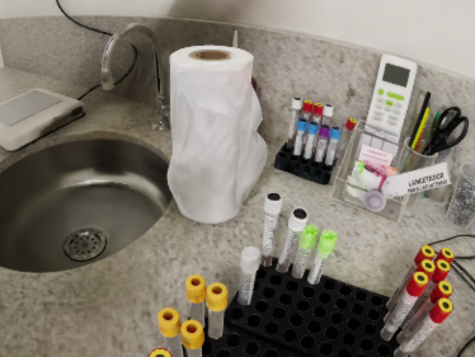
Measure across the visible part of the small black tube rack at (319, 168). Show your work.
Actual span ≈ 9.5 cm
Opposite edges: (276, 153), (333, 171)
Span in the image = √((333 − 276)² + (171 − 153)²) = 60 px
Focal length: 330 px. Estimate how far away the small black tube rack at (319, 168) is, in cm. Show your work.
Depth = focal length × actual span ÷ span in the image = 330 × 9.5 ÷ 60 = 52.2 cm
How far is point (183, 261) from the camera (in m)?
0.368
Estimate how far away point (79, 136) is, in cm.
63.1
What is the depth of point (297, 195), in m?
0.471
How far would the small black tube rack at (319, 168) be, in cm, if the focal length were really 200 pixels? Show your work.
Depth = focal length × actual span ÷ span in the image = 200 × 9.5 ÷ 60 = 31.7 cm
